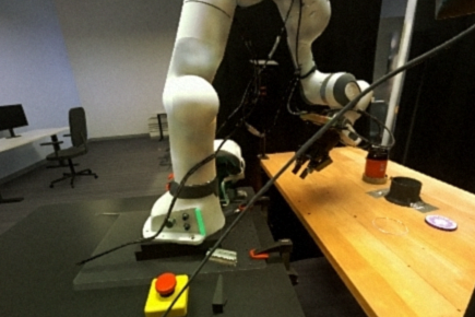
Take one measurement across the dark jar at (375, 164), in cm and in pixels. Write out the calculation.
True size: about 12.1 cm
Endpoints: (374, 178), (377, 147)
Size in pixels = sqrt((377 - 374)^2 + (178 - 147)^2) = 31 px
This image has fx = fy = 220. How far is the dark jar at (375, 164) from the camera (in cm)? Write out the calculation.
Depth = focal length * true size / size in pixels = 220 * 12.1 / 31 = 85.9 cm
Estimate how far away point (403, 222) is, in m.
0.637
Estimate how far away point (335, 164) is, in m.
1.091
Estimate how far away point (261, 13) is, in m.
1.111
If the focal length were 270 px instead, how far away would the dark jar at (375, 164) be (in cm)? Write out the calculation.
Depth = focal length * true size / size in pixels = 270 * 12.1 / 31 = 105.4 cm
